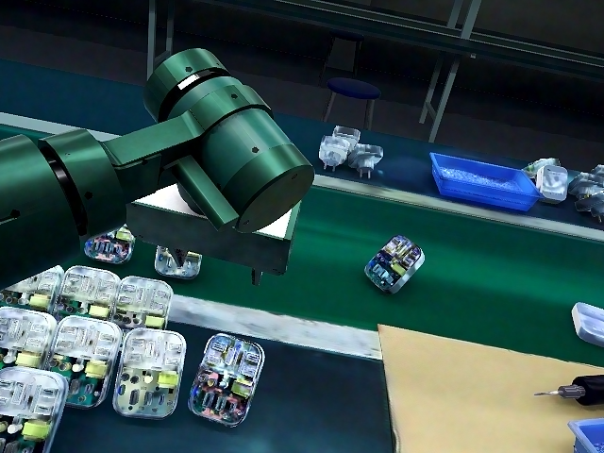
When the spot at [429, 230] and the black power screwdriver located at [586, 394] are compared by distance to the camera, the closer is the black power screwdriver located at [586, 394].
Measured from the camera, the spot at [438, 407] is fifty-seven centimetres away.
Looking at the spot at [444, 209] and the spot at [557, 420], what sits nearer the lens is the spot at [557, 420].
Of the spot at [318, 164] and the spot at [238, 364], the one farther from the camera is the spot at [318, 164].
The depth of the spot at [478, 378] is sixty-two centimetres.
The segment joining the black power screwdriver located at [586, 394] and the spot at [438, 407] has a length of nineteen centimetres.
